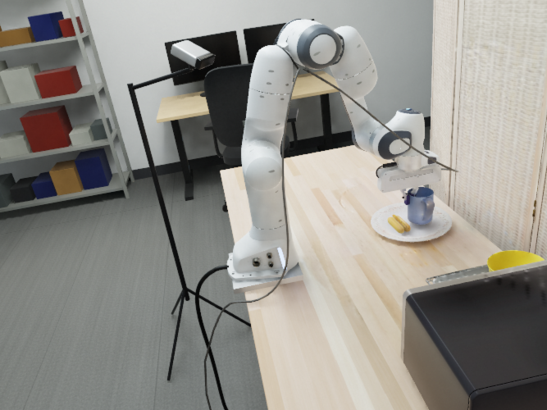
Input: How far does the surface at (219, 125) lie from the point of view of this shot?
Output: Depth: 10.2 feet.
Input: How far does the blue mug at pixel (419, 204) lie from the point of view of this shot?
Output: Depth: 4.9 feet.
Input: How far does the surface at (252, 165) lie from the point of view of this shot?
Output: Depth: 3.8 feet.
Input: How far does the surface at (234, 312) lie from the point of view of this shot?
Output: Depth: 8.2 feet.
Input: How far does the surface at (461, 365) lie from the point of view of this shot?
Output: Depth: 2.4 feet.
